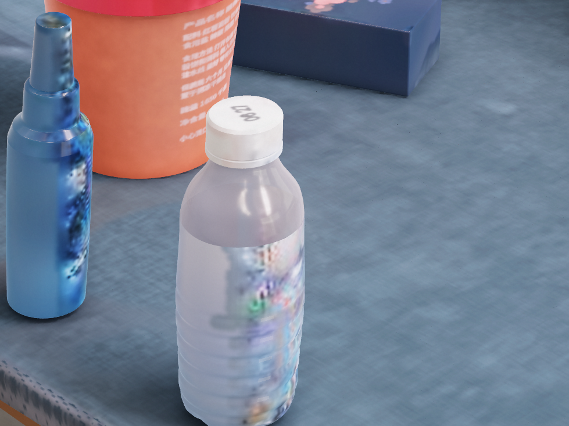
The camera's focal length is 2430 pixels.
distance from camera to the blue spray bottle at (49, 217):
45 in
